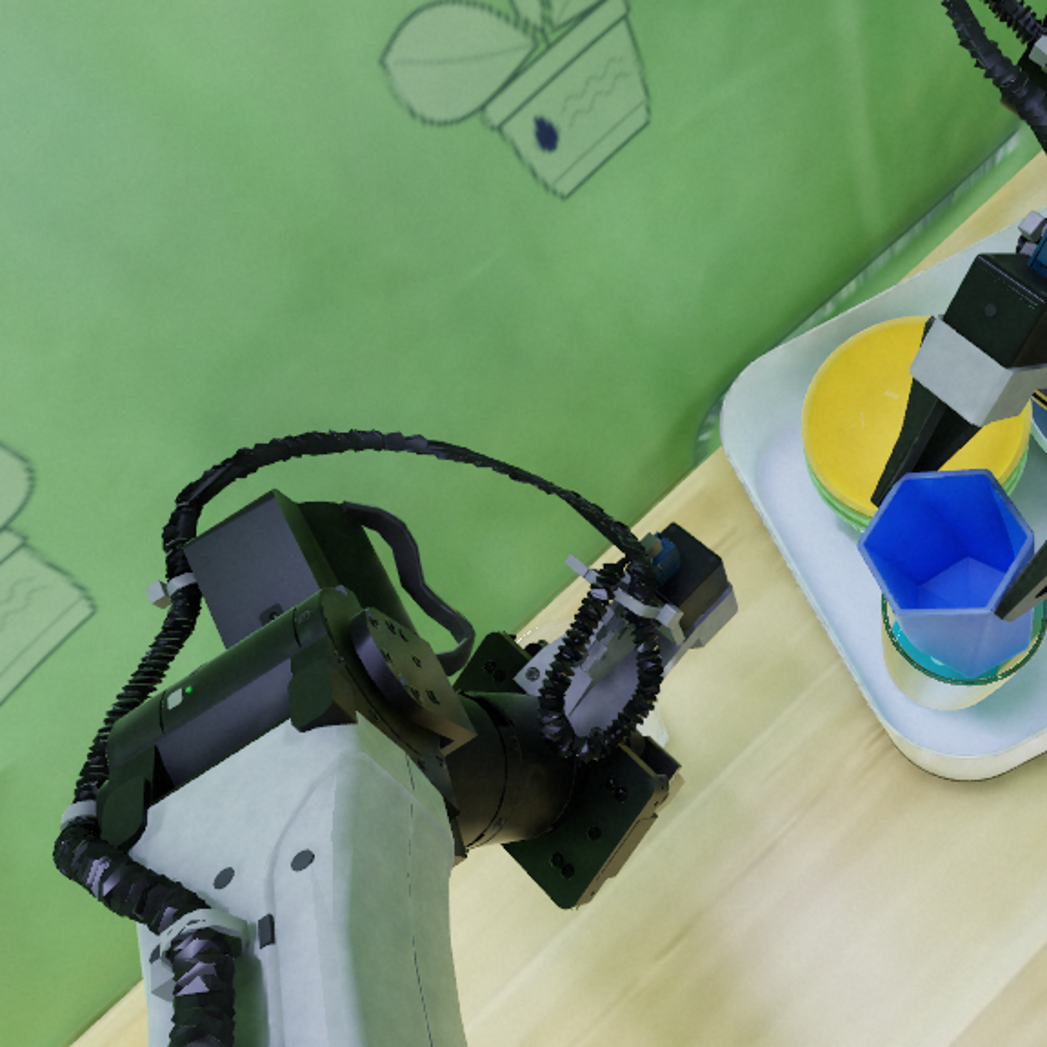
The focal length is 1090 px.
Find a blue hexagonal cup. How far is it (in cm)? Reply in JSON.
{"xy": [967, 549], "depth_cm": 50.4}
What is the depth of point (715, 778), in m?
0.59
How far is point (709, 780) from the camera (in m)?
0.59
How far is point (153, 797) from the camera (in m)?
0.26
